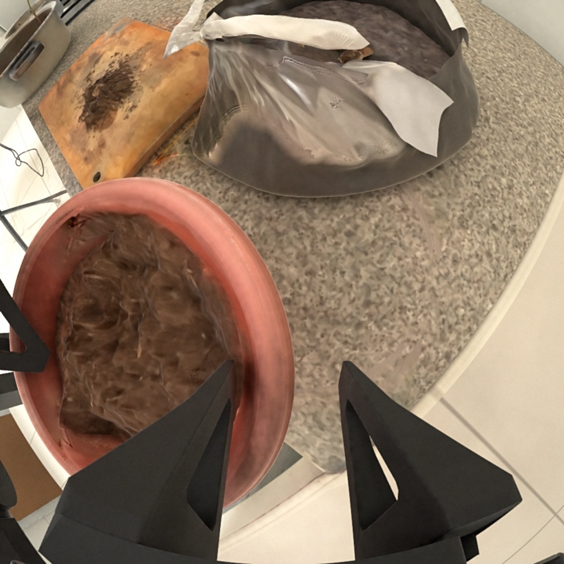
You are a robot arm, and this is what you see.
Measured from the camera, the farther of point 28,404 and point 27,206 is point 27,206.
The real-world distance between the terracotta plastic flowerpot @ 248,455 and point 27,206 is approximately 167.0 centimeters.
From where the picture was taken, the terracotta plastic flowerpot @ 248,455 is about 9.0 centimeters away.
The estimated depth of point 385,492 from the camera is 7.3 centimeters.
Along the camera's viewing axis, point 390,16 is 18.5 centimeters out.
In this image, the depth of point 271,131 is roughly 17.0 centimeters.
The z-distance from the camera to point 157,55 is 25.2 centimeters.
